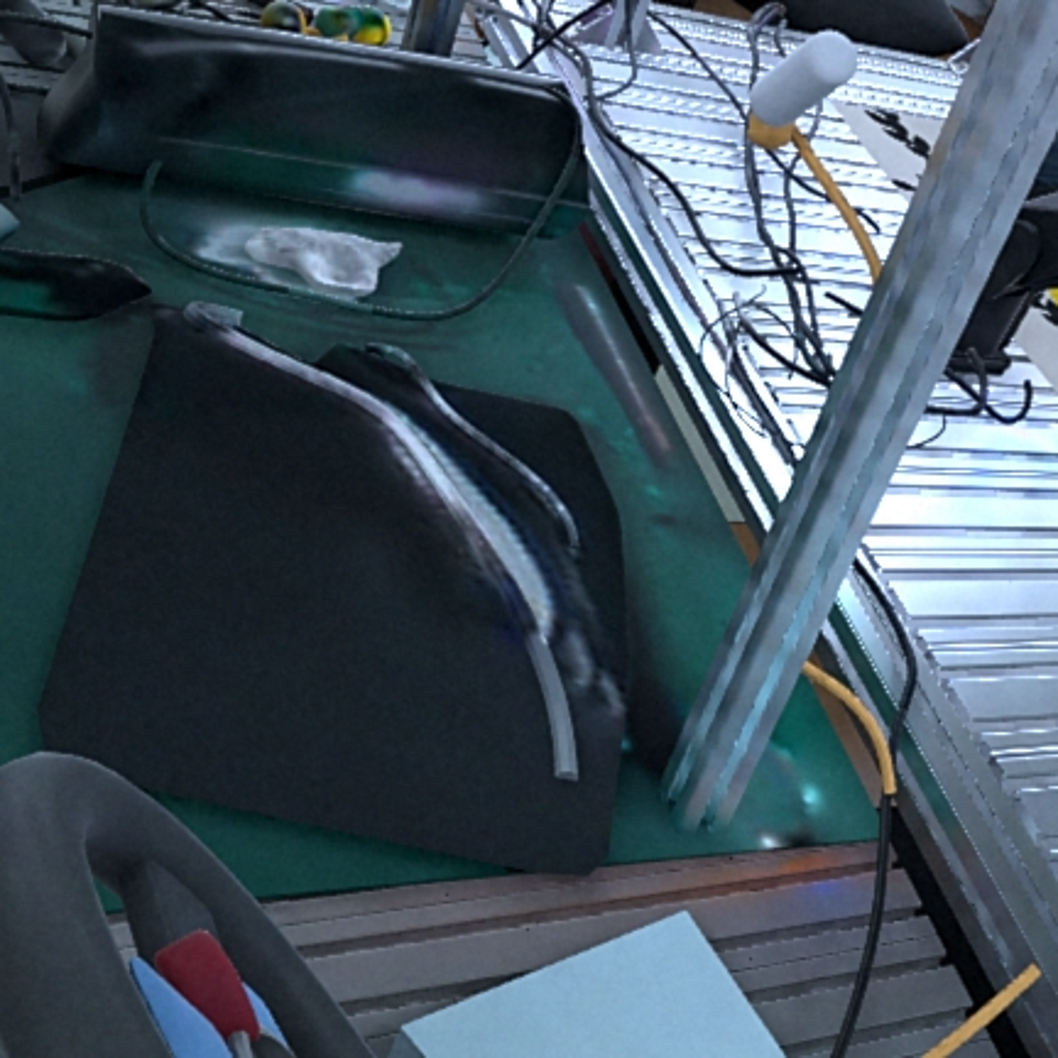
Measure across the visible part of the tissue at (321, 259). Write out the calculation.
Actual size ≈ 8.5 cm
Edges: (245, 247), (377, 269)
Size in the image = √((377 − 245)² + (269 − 247)²) = 134 px
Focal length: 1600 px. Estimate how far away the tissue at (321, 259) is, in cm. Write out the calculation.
Distance = focal length × actual size ÷ size in the image = 1600 × 8.5 ÷ 134 = 101.5 cm
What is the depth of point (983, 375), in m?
1.083
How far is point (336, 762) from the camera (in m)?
0.752
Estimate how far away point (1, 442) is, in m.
0.844
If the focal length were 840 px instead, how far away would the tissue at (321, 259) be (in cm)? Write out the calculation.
Distance = focal length × actual size ÷ size in the image = 840 × 8.5 ÷ 134 = 53.3 cm
